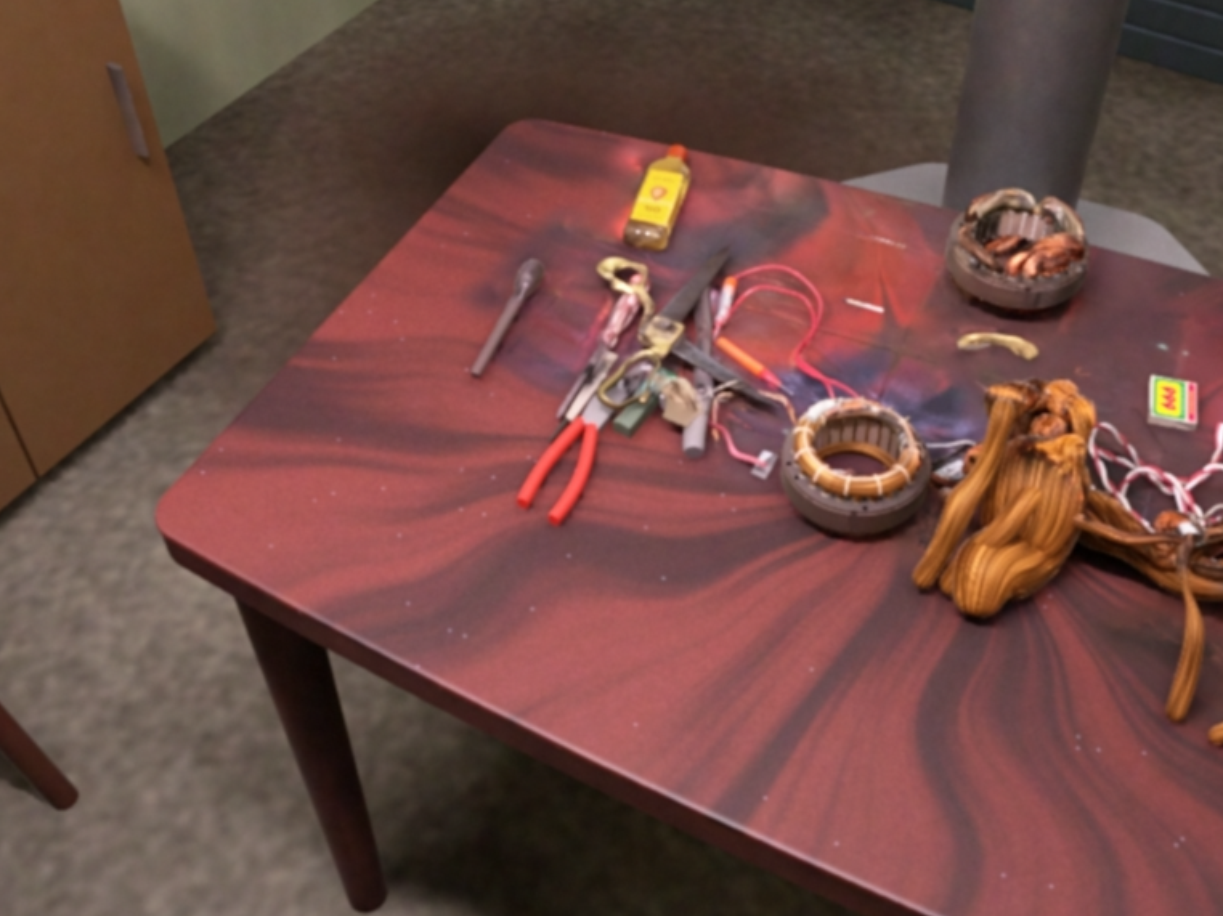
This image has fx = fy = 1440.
1. What's farther from the viewpoint: the stator at (902,441) or the motor stator at (1005,212)?
The motor stator.
2. Does the stator at (902,441) fit in 0.2 m of space side to side? Answer yes or no.
Yes.
3. How wide is the motor stator at (1005,212) in m?
Approximately 0.13 m.
